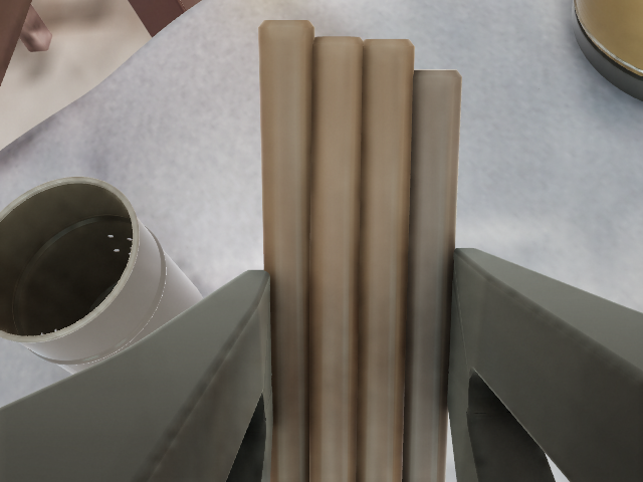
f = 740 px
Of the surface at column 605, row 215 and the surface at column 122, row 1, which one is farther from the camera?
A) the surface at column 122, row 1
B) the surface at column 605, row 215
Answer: A) the surface at column 122, row 1
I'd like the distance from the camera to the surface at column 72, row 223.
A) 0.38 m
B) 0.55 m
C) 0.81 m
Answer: A) 0.38 m
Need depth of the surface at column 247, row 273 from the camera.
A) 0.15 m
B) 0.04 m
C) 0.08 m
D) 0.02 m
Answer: C) 0.08 m
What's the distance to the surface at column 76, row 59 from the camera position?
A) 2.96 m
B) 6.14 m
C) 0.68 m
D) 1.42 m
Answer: D) 1.42 m
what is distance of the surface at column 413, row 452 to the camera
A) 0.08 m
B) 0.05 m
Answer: A) 0.08 m
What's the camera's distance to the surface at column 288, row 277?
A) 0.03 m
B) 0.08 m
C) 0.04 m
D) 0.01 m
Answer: B) 0.08 m
